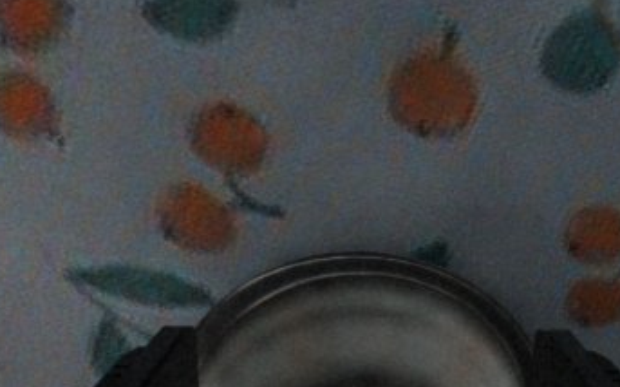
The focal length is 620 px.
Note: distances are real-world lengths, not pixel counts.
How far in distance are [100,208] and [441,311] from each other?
112mm

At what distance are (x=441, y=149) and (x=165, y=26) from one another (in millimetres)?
87

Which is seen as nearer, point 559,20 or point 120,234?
point 559,20

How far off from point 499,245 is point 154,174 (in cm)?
11.0

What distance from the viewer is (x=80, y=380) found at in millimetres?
221

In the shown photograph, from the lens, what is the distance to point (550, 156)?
0.182 m

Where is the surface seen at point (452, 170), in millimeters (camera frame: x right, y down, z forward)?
(44, -7, 186)

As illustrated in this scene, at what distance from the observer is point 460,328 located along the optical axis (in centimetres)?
19.2

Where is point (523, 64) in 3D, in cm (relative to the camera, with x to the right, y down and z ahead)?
(6.1, -3.7, 17.3)

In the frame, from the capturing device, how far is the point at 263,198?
0.635 ft

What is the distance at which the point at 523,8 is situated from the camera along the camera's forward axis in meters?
0.167

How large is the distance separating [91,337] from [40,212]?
0.046 metres

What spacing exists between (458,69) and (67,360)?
0.162 meters

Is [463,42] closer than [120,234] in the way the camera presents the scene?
Yes

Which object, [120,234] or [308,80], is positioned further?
[120,234]

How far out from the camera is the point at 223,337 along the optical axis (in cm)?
20.8

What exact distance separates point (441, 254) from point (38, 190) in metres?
0.128

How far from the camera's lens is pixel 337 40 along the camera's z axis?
17.5 cm

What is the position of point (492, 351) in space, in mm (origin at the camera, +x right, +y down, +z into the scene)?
(59, 51, 196)

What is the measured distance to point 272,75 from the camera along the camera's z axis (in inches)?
7.08

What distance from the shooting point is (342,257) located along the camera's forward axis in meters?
0.196
